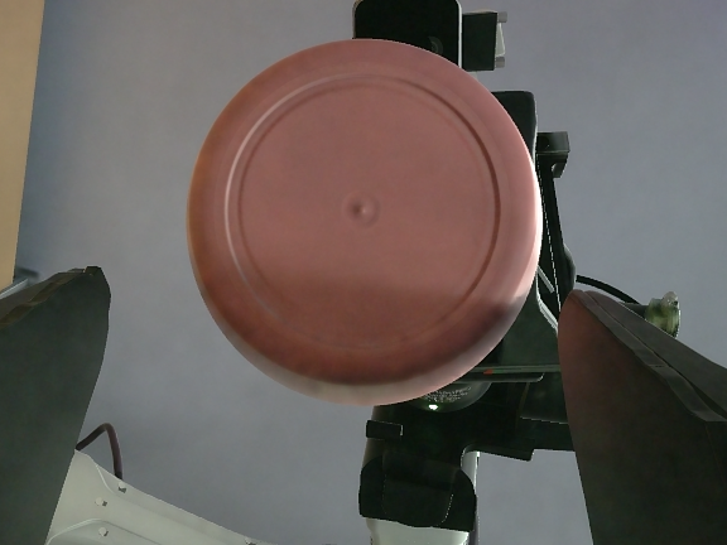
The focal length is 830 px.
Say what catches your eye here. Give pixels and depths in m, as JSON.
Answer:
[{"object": "red cup", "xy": [429, 223], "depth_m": 0.125}]

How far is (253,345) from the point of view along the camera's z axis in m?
0.126

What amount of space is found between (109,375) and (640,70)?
608 mm

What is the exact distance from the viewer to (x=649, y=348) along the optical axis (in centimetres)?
11.2

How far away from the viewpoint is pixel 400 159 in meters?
0.125

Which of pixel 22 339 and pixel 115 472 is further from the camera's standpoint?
pixel 115 472

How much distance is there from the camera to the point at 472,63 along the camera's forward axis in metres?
0.336

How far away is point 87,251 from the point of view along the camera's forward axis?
83.6 centimetres

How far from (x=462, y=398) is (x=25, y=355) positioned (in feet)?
0.902

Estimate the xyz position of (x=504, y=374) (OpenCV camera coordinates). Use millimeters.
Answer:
(47, 34, 277)

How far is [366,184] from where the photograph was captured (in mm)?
125

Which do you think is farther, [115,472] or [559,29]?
[559,29]

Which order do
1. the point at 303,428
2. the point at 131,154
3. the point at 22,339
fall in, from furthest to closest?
the point at 303,428, the point at 131,154, the point at 22,339

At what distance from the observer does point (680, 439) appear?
9.5 centimetres

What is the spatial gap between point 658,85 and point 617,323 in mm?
700

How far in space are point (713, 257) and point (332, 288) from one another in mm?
754

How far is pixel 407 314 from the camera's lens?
4.90 inches

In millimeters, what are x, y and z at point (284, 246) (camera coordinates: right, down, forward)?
(-12, -4, 125)
